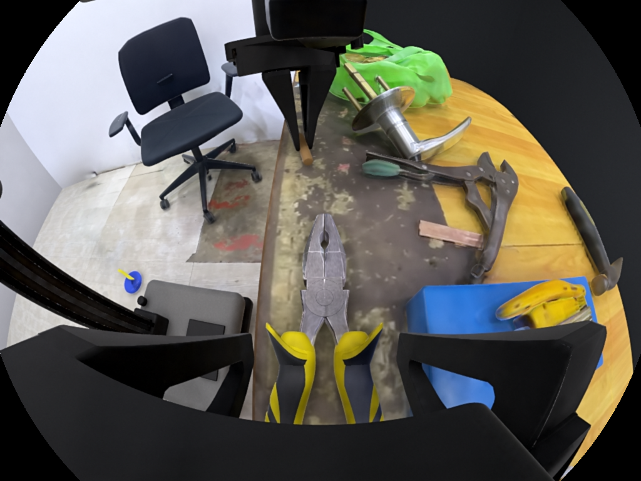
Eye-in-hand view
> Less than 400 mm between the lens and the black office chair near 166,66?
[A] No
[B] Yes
[A]
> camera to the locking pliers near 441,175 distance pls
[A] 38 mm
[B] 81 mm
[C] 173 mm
[C]
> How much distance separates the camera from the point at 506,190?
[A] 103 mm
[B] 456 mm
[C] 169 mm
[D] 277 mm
[C]
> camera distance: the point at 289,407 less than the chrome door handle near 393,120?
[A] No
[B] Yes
[B]
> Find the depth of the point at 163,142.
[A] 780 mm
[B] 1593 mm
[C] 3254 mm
[A]
